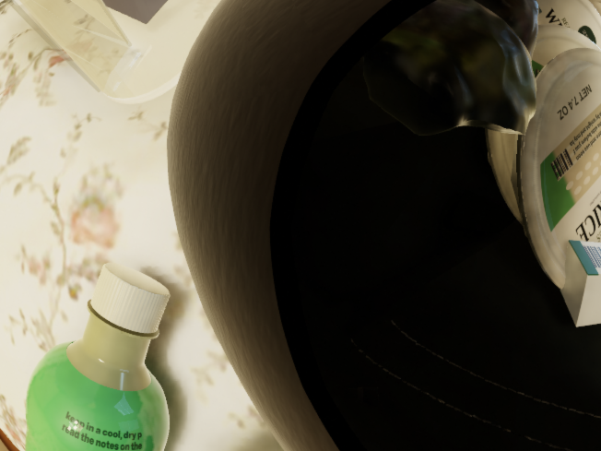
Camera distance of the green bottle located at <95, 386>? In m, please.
0.091m
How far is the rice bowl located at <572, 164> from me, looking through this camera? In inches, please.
4.5in
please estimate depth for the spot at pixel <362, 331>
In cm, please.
13.1cm
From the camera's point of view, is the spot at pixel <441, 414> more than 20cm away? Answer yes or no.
no
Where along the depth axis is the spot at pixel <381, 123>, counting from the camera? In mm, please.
184mm
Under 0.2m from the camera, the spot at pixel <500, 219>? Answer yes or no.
yes
